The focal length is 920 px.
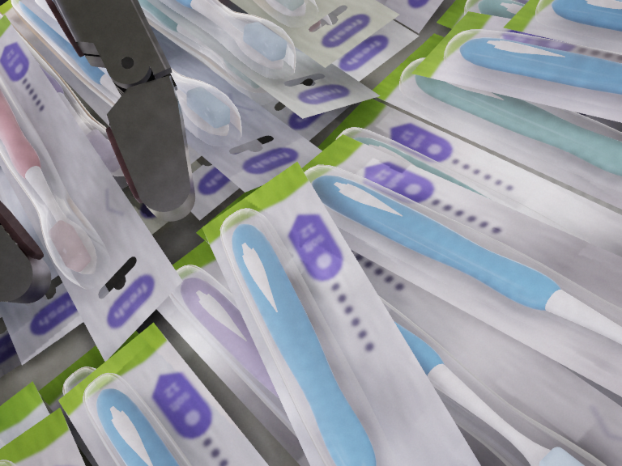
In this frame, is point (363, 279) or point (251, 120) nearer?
point (363, 279)

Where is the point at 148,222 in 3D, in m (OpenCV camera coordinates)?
(-0.072, -0.005, 0.408)

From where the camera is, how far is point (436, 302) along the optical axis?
0.32 meters

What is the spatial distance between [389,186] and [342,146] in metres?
0.03

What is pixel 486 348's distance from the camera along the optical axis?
0.992 ft

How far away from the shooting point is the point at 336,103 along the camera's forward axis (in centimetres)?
39.8

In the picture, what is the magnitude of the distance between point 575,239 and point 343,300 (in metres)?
0.08

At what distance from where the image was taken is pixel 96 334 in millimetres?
373

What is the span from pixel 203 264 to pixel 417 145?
10.3 centimetres

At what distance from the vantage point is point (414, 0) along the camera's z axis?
1.444 feet

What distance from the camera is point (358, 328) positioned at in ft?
1.01

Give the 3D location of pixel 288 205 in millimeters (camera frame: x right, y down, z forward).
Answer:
(-8, -11, 350)

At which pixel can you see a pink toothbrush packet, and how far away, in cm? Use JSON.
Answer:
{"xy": [53, 201], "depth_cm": 40.2}

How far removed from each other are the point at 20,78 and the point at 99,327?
0.17 meters

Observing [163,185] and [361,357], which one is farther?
[163,185]

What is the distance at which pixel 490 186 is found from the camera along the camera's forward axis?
1.203 feet

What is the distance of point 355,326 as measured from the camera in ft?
1.01

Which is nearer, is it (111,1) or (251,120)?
(111,1)
